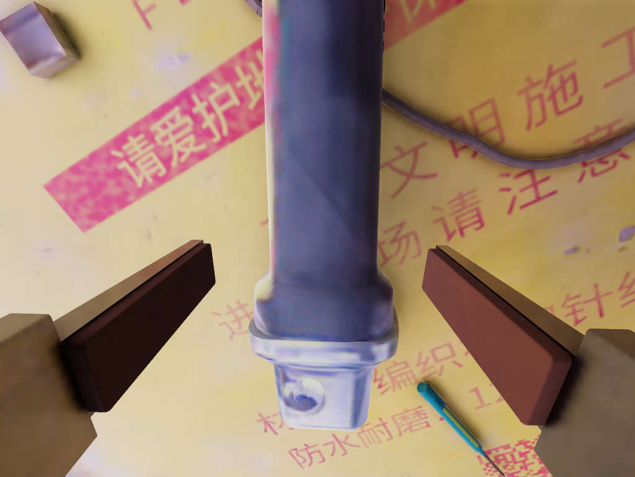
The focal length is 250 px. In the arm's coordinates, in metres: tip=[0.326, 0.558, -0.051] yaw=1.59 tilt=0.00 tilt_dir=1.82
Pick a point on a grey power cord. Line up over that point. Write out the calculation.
Grey power cord: at (400, 107)
Spot straight below the gripper: (319, 241)
Gap right in the picture ≈ 0.049 m
Gap up in the picture ≈ 0.064 m
Picture right, in the arm's axes = (cos(yaw), sin(yaw)) = (cos(1.59), sin(1.59)) = (-0.019, 1.000)
Picture up, in the arm's axes = (-sin(yaw), cos(yaw)) = (-1.000, -0.019)
Move = gap right × picture right + gap up × picture up = 0.049 × (-0.019, 1.000) + 0.064 × (-1.000, -0.019) = (-0.065, 0.048) m
Target = tip + move = (0.326, 0.558) + (-0.065, 0.048) = (0.261, 0.606) m
Distance to move = √((-0.065)² + 0.048²) = 0.081 m
Lined up to begin with (within 0.02 m)? 0.081 ≥ 0.02, so no
